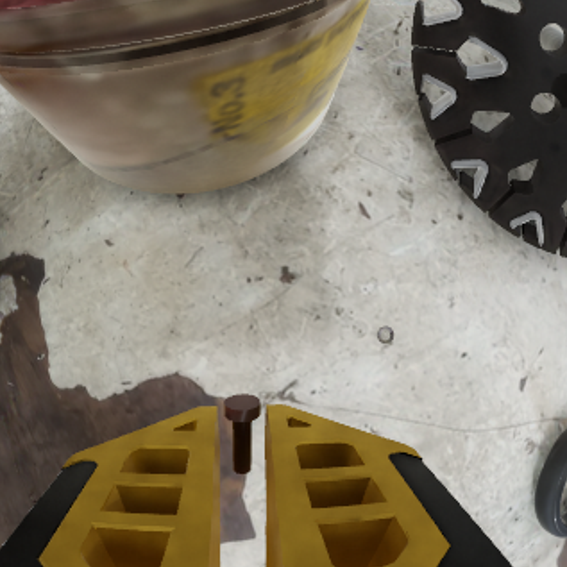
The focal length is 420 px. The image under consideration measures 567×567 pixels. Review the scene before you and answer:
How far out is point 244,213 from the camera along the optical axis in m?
0.17

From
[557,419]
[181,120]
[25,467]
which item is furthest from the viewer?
[557,419]

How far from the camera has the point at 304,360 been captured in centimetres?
16.2

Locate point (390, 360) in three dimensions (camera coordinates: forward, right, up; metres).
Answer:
(0.165, 0.044, -0.031)

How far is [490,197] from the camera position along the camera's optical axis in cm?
16.5

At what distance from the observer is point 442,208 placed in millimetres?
178

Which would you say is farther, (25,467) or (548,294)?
(548,294)

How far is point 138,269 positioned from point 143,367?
1.59 inches

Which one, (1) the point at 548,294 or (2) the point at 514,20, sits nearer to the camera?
(2) the point at 514,20

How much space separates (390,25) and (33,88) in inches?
7.37

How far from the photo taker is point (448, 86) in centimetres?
14.1

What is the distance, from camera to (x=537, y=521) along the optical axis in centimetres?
15.8

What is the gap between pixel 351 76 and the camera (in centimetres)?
18.6

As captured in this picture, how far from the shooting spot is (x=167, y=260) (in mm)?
164

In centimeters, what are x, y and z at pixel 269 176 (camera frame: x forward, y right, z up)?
(17.3, -0.5, 4.6)

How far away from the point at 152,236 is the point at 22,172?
0.255 feet

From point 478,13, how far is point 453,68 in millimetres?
25
